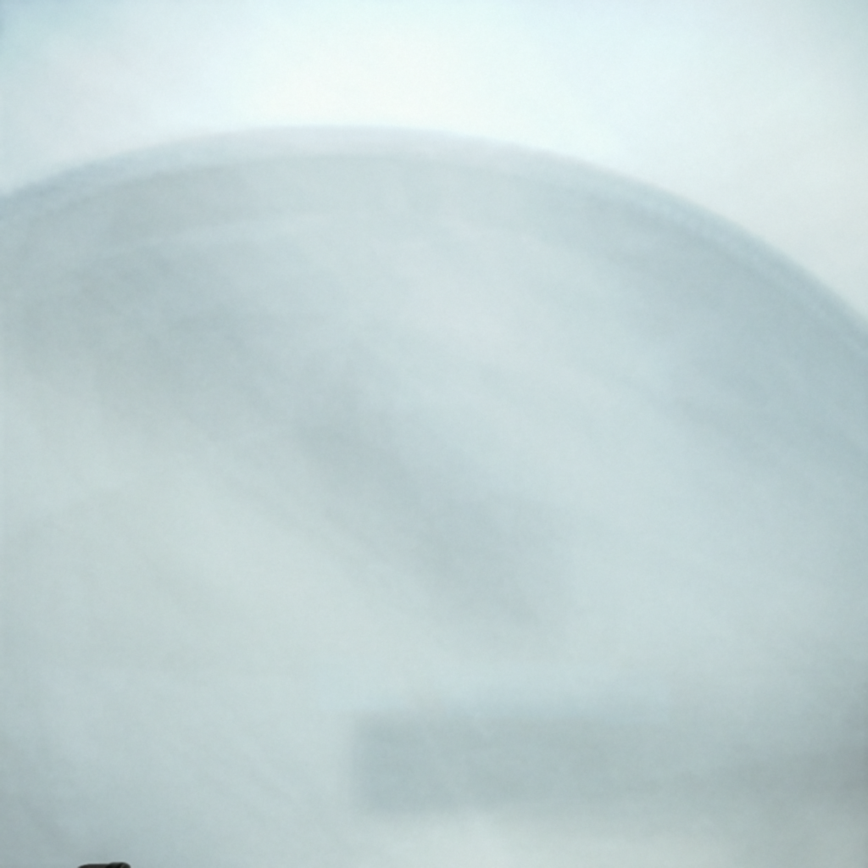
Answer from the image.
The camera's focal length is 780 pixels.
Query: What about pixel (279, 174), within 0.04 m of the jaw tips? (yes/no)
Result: no
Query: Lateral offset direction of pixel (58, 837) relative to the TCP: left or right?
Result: left
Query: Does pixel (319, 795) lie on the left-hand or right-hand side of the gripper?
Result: left
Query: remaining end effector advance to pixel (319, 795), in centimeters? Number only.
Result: 0.9
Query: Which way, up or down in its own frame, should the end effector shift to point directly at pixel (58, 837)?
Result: down
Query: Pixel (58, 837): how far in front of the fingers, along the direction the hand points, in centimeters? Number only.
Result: 0.9
